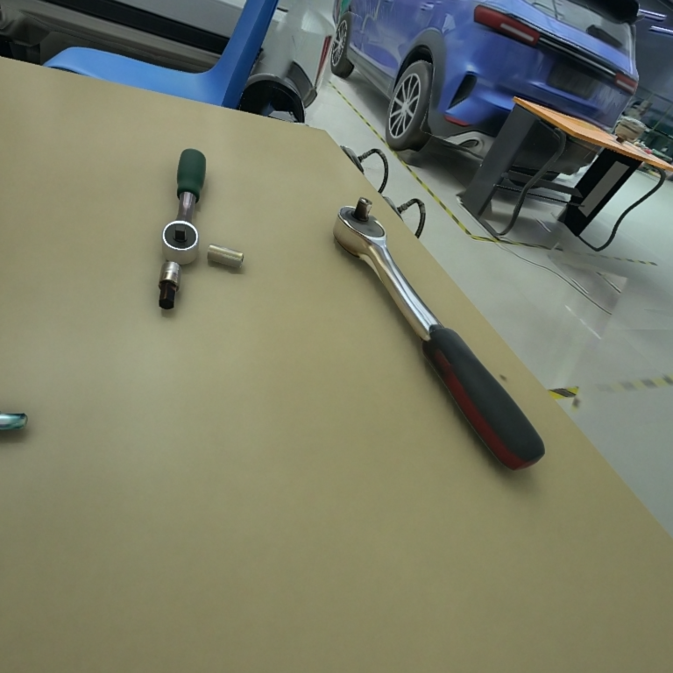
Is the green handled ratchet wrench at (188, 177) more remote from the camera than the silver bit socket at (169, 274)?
yes
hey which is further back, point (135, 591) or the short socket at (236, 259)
the short socket at (236, 259)
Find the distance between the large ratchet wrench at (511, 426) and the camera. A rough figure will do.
21 centimetres
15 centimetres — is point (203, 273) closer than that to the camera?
no
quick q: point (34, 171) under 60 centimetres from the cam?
yes
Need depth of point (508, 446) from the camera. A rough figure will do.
21 centimetres
